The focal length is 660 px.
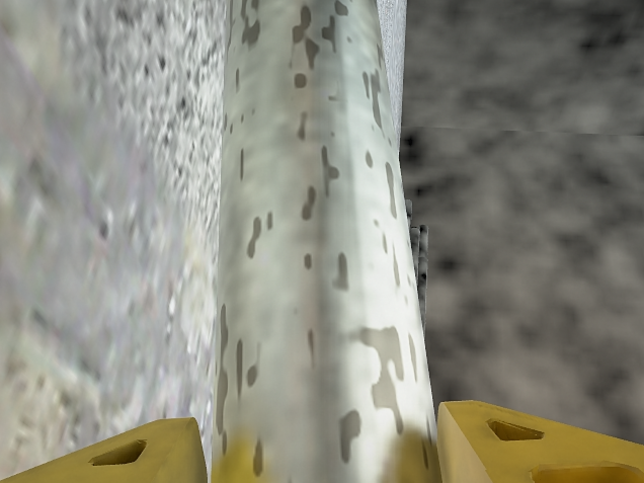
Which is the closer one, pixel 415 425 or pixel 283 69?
pixel 415 425

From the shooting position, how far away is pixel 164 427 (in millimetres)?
84

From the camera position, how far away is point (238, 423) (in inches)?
3.52

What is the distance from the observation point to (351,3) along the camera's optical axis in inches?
5.11

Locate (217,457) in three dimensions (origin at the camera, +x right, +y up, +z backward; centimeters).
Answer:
(-1.5, -3.0, -9.2)

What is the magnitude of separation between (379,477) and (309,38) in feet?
0.253

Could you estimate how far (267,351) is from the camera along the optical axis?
0.091 metres

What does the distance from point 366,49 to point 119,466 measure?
8.6cm

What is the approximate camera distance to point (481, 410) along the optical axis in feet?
0.273

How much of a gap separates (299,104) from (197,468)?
2.37 inches

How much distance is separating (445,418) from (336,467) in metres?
0.016

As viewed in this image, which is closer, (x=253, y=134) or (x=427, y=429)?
(x=427, y=429)

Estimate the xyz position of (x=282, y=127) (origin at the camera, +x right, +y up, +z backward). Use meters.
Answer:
(-0.007, 0.019, -0.111)

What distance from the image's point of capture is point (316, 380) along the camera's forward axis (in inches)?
3.45

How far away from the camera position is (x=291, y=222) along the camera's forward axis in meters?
0.101

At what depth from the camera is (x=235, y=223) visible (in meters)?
0.107

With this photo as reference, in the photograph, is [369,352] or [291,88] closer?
[369,352]

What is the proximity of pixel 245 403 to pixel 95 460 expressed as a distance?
21mm

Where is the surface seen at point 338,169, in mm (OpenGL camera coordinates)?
(3, 12, -106)

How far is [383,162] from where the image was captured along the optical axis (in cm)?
11.3

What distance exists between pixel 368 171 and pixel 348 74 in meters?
0.021
